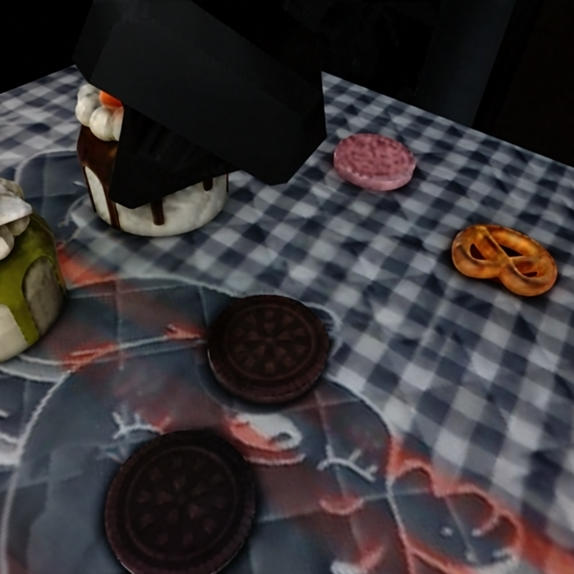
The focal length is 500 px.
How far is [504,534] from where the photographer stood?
15.8 cm

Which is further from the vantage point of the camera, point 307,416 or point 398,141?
point 398,141

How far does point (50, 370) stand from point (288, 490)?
96 millimetres

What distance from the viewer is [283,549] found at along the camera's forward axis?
5.91 inches

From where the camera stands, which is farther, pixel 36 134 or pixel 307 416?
pixel 36 134

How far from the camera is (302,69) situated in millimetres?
124

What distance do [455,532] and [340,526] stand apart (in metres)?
0.036

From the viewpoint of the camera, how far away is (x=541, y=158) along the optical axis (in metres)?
0.306

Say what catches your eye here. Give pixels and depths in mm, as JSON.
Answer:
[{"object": "pink cookie", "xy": [390, 159], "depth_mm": 279}, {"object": "dark chocolate sandwich cookie", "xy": [291, 345], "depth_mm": 192}, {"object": "dark round cookie", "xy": [180, 510], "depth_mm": 151}, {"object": "brown pretzel", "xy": [468, 259], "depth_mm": 228}]

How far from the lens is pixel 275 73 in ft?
0.387

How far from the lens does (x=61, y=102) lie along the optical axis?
30.2 cm

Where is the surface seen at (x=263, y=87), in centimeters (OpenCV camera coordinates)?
(-0.6, -4.6, 11.7)

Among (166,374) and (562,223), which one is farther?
(562,223)

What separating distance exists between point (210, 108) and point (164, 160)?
59 millimetres

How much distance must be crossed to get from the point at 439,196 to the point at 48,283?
0.197 meters

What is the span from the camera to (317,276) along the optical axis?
225 mm

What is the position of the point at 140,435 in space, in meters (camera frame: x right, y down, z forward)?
(-0.049, 0.050, 0.170)

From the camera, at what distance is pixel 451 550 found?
0.503 ft
